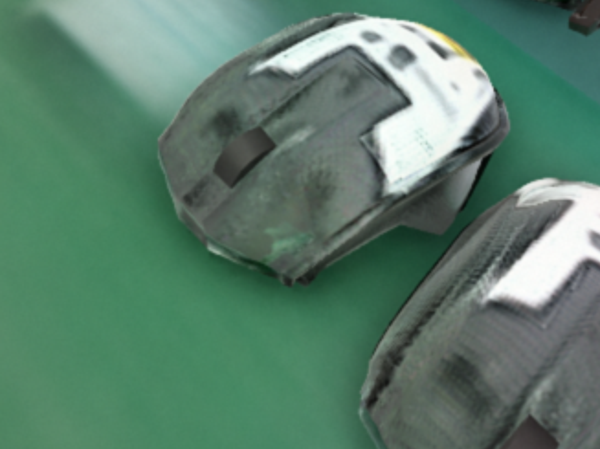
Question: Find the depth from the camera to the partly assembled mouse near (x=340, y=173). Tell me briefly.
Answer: Looks like 127 millimeters.

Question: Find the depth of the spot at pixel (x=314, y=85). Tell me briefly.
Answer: Looks like 131 millimeters.

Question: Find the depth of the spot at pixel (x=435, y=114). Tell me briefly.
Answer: Looks like 136 millimeters.

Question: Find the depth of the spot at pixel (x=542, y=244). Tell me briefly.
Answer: Looks like 122 millimeters.

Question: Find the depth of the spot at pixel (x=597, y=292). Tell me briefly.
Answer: Looks like 112 millimeters.

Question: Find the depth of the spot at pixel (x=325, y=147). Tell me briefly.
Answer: Looks like 128 millimeters.

